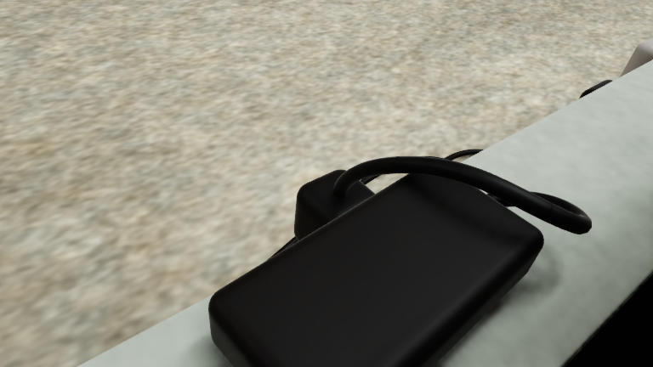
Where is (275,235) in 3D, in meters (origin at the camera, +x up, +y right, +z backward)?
(-0.084, -0.081, -0.787)

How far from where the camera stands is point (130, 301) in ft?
2.208

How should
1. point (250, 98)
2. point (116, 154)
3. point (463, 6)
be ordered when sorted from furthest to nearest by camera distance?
point (463, 6), point (250, 98), point (116, 154)

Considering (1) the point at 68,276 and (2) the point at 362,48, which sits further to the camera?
(2) the point at 362,48

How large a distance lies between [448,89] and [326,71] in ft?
0.981

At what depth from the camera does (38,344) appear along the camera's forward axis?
24.20 inches

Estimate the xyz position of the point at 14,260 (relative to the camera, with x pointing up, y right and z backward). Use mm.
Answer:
(-110, -447, -703)

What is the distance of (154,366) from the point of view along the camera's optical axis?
0.179 m

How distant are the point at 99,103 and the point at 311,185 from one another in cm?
87.4

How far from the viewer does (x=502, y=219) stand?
0.211 m

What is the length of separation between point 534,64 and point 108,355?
54.09 inches

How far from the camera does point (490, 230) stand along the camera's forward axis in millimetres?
205

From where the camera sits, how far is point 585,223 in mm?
198

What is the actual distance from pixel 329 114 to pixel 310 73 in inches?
6.76

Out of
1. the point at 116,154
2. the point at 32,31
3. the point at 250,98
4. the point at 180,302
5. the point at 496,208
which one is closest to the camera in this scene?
the point at 496,208

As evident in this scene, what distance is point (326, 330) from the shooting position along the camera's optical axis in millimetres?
163

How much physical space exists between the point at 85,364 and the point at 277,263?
0.254ft

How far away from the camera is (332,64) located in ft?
4.007

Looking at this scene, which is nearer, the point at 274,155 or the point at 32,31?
the point at 274,155

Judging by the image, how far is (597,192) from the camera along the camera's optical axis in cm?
27.9

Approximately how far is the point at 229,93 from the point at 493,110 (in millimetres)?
603

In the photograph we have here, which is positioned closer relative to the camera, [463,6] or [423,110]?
[423,110]

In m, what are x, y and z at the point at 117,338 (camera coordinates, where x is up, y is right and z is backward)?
(-0.199, -0.268, -0.631)
